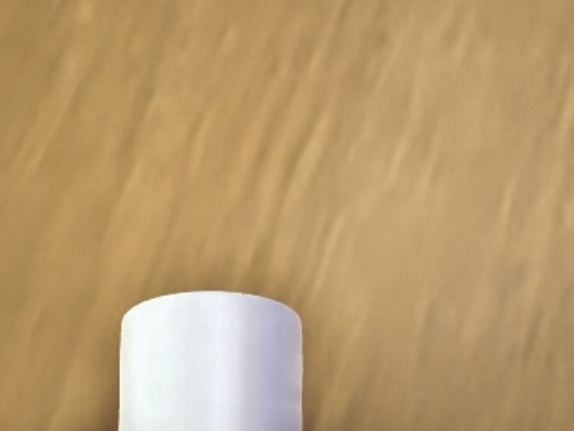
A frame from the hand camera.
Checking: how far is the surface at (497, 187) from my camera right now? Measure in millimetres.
Maybe 133 mm.

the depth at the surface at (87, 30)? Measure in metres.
Looks like 0.145 m.

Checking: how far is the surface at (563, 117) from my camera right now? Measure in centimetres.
Roughly 13.7 cm from the viewpoint.

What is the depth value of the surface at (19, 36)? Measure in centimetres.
That's 14.5 cm.

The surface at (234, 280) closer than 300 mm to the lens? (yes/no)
Yes

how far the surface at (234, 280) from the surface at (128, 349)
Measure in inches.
About 1.3 in.

